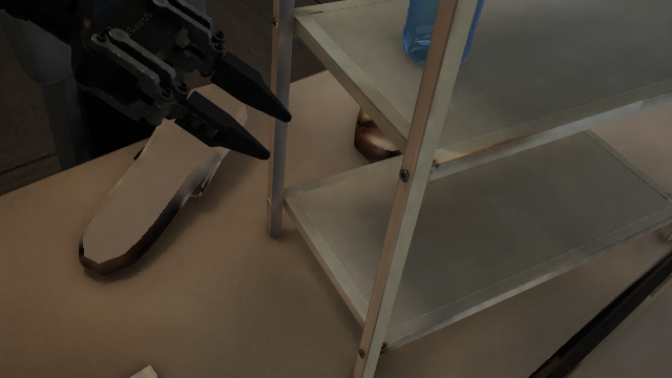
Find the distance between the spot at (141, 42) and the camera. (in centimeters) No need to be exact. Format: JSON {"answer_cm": 37}
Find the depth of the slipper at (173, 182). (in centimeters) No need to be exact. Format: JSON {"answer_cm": 80}
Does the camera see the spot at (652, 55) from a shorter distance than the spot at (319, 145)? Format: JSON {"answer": true}
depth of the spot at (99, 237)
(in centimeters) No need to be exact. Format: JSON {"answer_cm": 75}
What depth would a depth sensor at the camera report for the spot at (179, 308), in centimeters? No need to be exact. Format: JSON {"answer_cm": 73}
